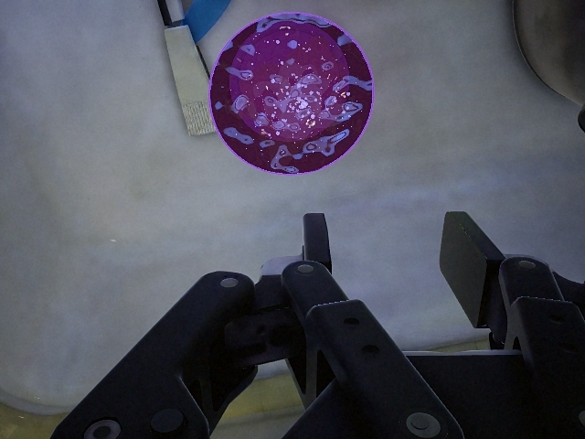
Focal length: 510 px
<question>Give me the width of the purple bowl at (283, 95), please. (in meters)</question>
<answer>0.122 m</answer>
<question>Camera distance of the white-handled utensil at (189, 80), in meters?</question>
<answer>0.400 m</answer>
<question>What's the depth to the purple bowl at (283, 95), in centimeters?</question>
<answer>37.5 cm</answer>
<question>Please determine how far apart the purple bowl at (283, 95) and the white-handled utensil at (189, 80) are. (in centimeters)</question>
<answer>8.0 cm</answer>
